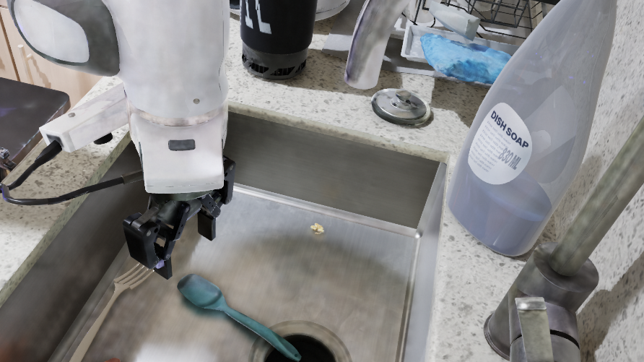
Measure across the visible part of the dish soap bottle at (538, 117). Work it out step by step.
Physical size ≈ 10.5 cm
Opposite edges: (485, 94), (588, 140)
Size in pixels = √((588 − 485)² + (140 − 94)²) = 113 px
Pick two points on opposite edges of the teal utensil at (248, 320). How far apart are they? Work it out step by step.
Physical size ≈ 17.5 cm
Opposite edges: (180, 280), (296, 349)
Size in pixels = √((296 − 180)² + (349 − 280)²) = 135 px
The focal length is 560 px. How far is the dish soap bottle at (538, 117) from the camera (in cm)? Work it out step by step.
Depth = focal length × physical size / size in pixels = 560 × 10.5 / 113 = 52.0 cm
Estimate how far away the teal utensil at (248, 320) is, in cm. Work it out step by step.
Depth = focal length × physical size / size in pixels = 560 × 17.5 / 135 = 72.6 cm
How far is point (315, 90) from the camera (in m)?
0.784
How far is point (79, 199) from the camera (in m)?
0.613
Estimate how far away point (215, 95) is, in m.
0.457
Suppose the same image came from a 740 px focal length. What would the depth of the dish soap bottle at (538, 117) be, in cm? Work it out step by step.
Depth = focal length × physical size / size in pixels = 740 × 10.5 / 113 = 68.8 cm
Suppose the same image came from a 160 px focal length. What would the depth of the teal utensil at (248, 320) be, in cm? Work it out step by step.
Depth = focal length × physical size / size in pixels = 160 × 17.5 / 135 = 20.7 cm
